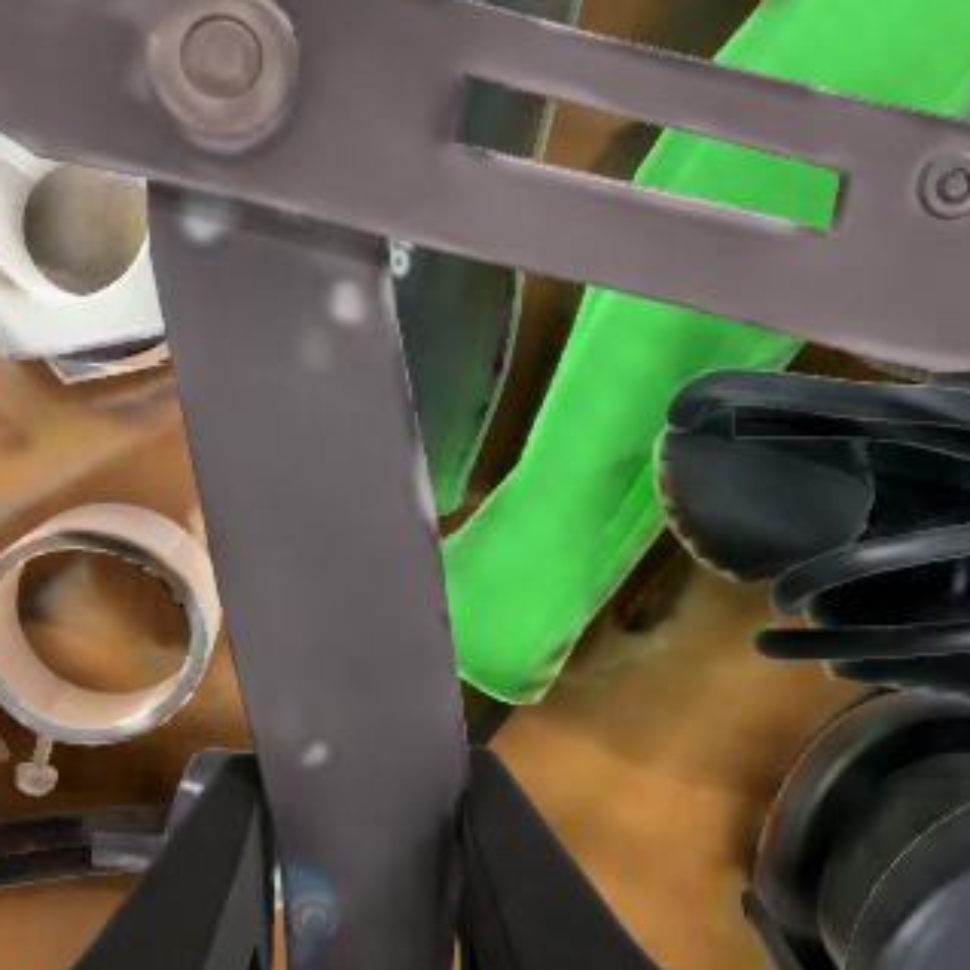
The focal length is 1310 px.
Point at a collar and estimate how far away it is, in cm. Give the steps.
Pixel: (123, 532)
Endpoints: (30, 533), (148, 731)
Size in the image = sqrt((148 - 30)^2 + (731 - 533)^2) = 230 px
Physical size: about 2.8 cm
Depth = focal length * physical size / size in the image = 1310 * 2.8 / 230 = 15.9 cm
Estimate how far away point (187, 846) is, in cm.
8.8
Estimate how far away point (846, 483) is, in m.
0.141
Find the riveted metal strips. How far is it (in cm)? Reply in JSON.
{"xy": [260, 187], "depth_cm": 8.4}
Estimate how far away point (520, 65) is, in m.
0.082
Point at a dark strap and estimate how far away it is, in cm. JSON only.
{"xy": [77, 843], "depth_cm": 17.5}
